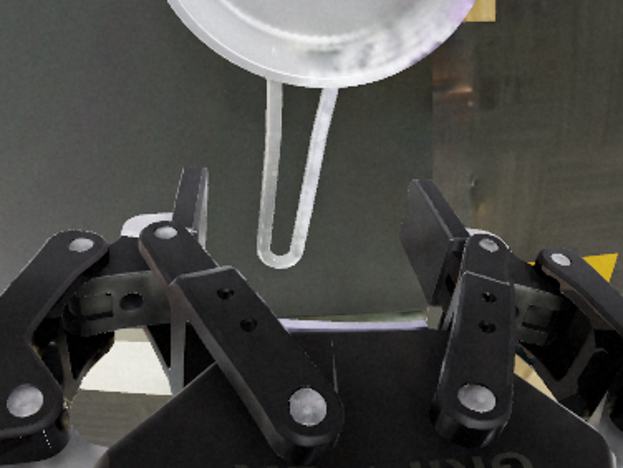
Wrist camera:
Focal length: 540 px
measured depth of pixel x=557, y=369 = 12.2 cm
pixel x=279, y=78 farther than pixel x=183, y=253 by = 8.4 cm
distance from camera to pixel x=481, y=351 = 8.5 cm
sensor-to-pixel x=206, y=319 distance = 8.3 cm
